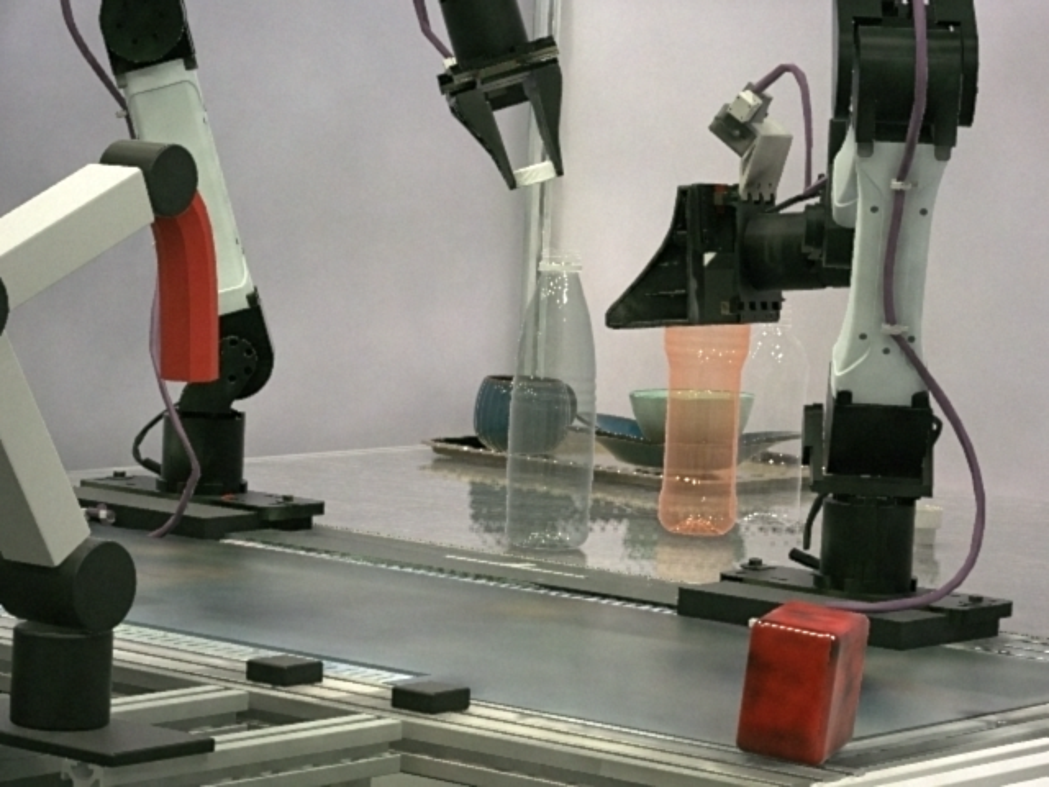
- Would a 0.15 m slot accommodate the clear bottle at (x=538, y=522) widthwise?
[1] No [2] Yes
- [2] Yes
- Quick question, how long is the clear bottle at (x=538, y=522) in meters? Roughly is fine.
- 0.2 m
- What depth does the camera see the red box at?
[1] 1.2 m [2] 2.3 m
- [2] 2.3 m
